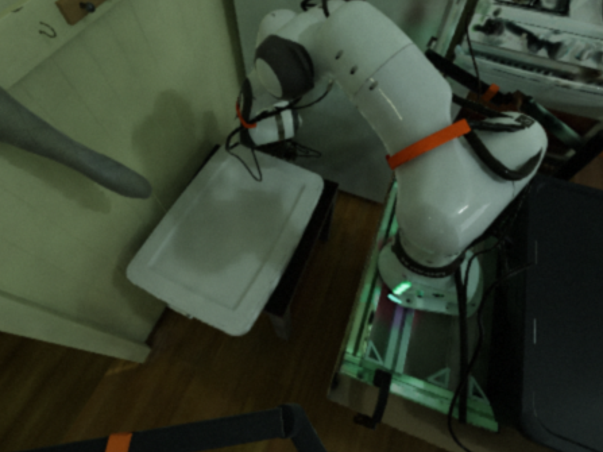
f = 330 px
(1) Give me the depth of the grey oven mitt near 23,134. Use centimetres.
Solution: 52.2cm
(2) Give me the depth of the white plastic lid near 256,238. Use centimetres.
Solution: 100.7cm
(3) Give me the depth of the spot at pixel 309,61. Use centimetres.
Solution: 46.8cm
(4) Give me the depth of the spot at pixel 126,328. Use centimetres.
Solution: 124.9cm
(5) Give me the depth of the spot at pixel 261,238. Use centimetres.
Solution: 100.7cm
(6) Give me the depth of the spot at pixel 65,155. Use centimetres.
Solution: 56.4cm
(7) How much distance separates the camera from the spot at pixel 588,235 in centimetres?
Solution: 64.2cm
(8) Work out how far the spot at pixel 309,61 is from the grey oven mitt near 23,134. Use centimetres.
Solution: 48.0cm
